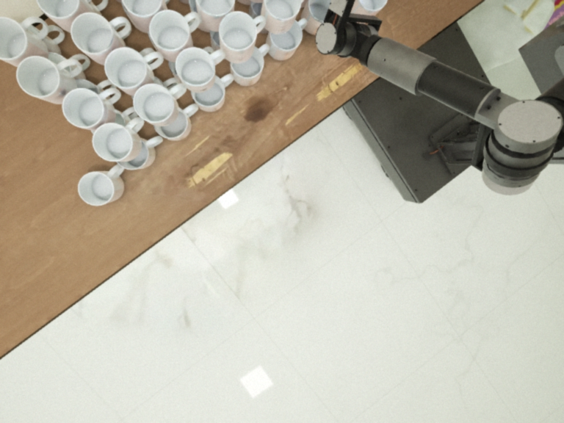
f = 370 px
how much deeper in the frame is the spot at pixel (x=371, y=128) than the spot at pixel (x=507, y=125)
Report lengths in mm. -> Around 880 millimeters
need distance the spot at pixel (x=414, y=17) to the mug seen at (x=173, y=29)
Report lengths in mm. -> Around 675 millimeters
Please determine how far apart the spot at pixel (x=39, y=271) and the spot at pixel (x=399, y=147) are. Report lengths in mm. -> Around 1265 millimeters
Is it the case that the spot at pixel (x=414, y=17) is closer to the camera than the mug seen at (x=173, y=29)? Write 1 for yes and 0 for no. -> 0
Report the depth value at the spot at pixel (x=39, y=271). Report lengths in mm. -> Around 1000 millimeters
Please identify which of the spot at pixel (x=133, y=87) and the spot at pixel (x=291, y=64) is nearest the camera. -> The spot at pixel (x=133, y=87)
How far does the spot at pixel (x=507, y=125) sit from the spot at pixel (x=133, y=87), in mm? -> Around 712 millimeters
